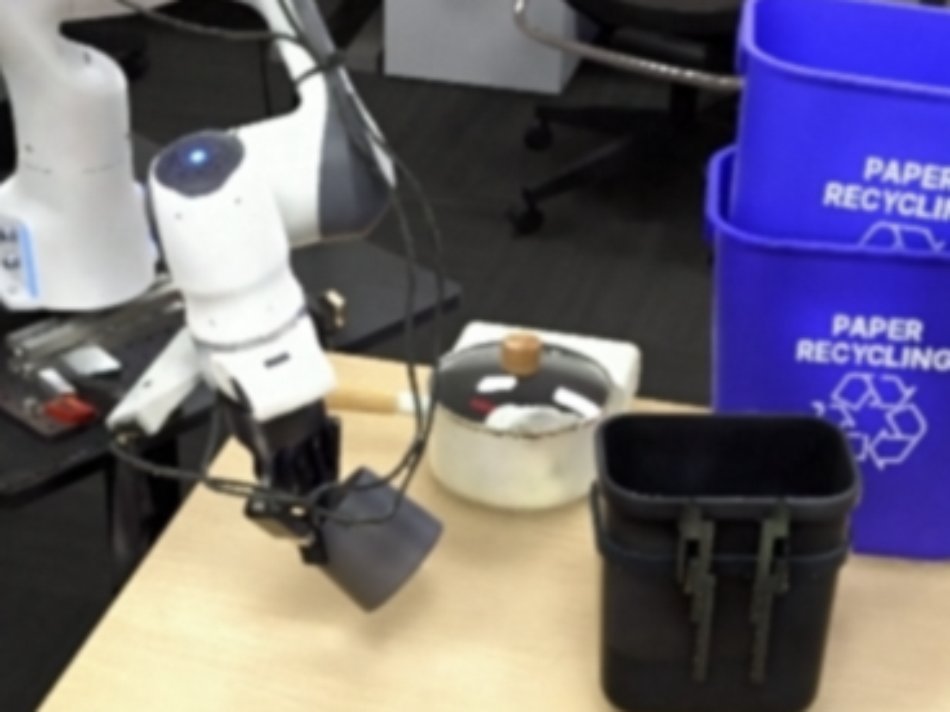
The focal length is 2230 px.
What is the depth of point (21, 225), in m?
2.193
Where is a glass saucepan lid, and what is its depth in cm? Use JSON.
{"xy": [509, 380], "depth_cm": 198.3}
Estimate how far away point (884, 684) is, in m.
1.772
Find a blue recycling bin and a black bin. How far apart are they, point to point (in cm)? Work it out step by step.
Blue recycling bin: pixel (917, 107), depth ≈ 169.6 cm
Black bin: pixel (809, 465), depth ≈ 172.0 cm
Difference in the image plane ≈ 28.3 cm
Depth difference = 172.0 − 169.6 = 2.4 cm
Total distance = √(difference in the image plane² + depth difference²) = √(28.3² + 2.4²) = 28.4 cm
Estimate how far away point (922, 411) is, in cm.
182.7
